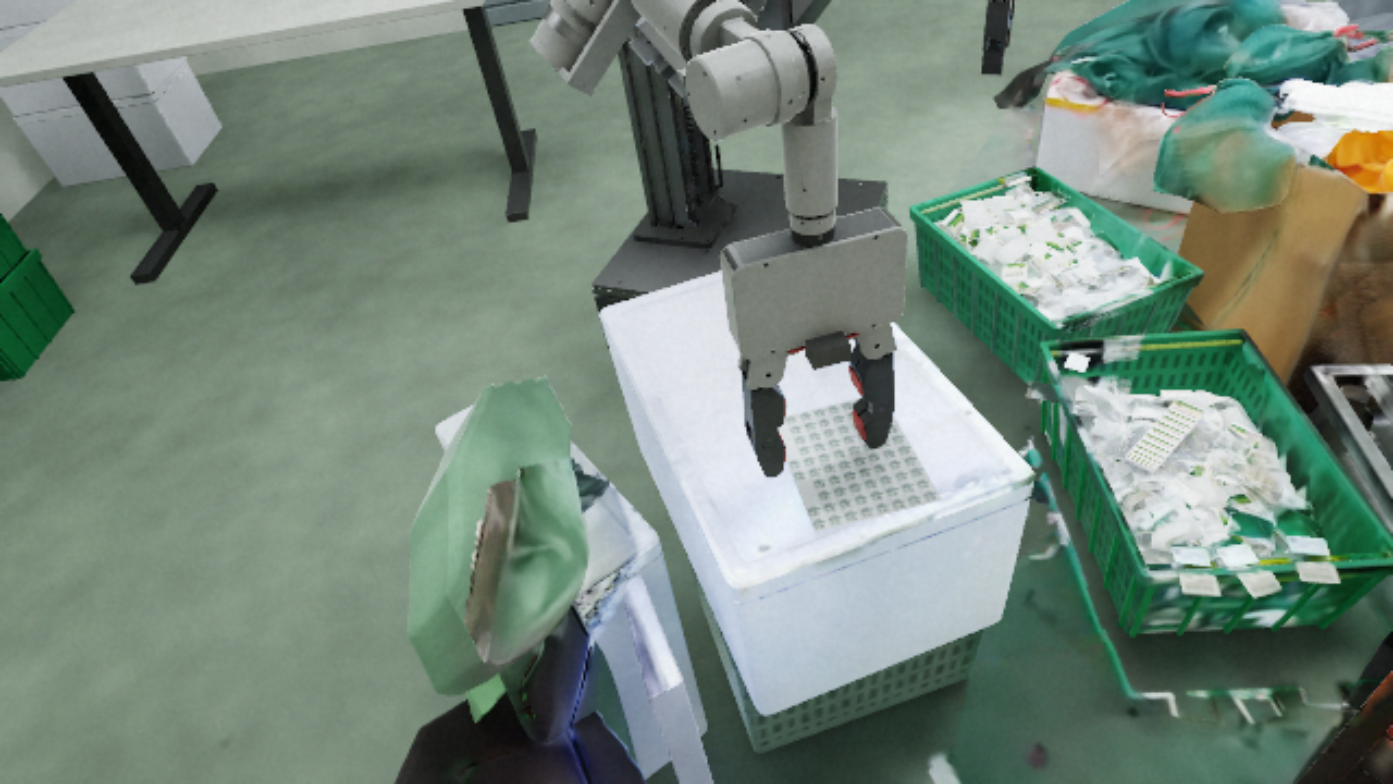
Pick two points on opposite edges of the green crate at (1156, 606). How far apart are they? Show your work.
Actual size ≈ 59.2 cm
Opposite edges: (1156, 333), (1275, 631)
Apparent size = √((1275 - 1156)² + (631 - 333)²) = 321 px
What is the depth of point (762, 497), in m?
0.991
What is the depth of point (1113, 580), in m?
1.468
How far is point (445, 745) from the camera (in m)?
0.931
